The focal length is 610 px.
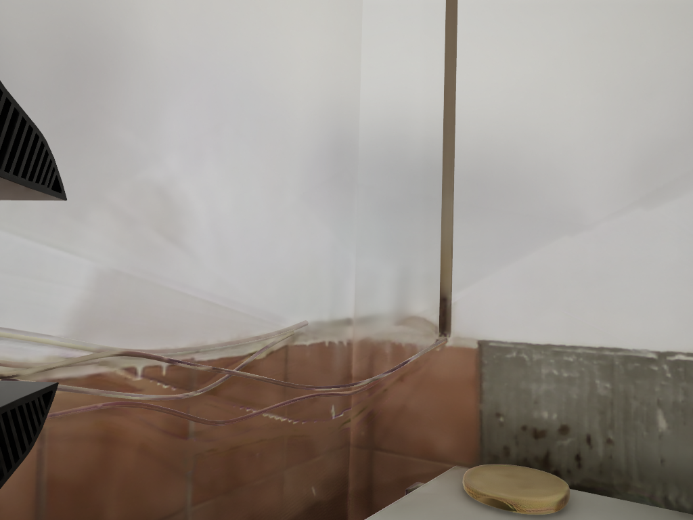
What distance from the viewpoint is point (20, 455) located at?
0.148 meters

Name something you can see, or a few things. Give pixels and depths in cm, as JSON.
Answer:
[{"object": "yellow dough disc", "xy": [522, 487], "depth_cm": 82.9}]

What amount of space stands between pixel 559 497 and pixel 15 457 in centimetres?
78.8

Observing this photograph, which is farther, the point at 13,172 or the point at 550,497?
the point at 550,497

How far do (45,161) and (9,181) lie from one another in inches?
0.63

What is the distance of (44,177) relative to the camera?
0.156m

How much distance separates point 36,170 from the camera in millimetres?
151

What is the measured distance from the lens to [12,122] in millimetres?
142

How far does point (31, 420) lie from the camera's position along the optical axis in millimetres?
153

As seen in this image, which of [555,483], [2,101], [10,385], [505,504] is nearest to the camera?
[2,101]

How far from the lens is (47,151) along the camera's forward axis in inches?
6.15

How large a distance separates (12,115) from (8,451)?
79mm

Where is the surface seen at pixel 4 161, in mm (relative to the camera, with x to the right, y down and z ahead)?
(-78, -22, 138)

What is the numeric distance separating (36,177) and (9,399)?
5.4cm

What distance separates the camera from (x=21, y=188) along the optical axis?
0.149m

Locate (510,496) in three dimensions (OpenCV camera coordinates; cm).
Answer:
(21.5, 31.0, 79.5)

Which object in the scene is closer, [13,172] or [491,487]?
[13,172]

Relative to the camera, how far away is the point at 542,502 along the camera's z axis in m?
0.780
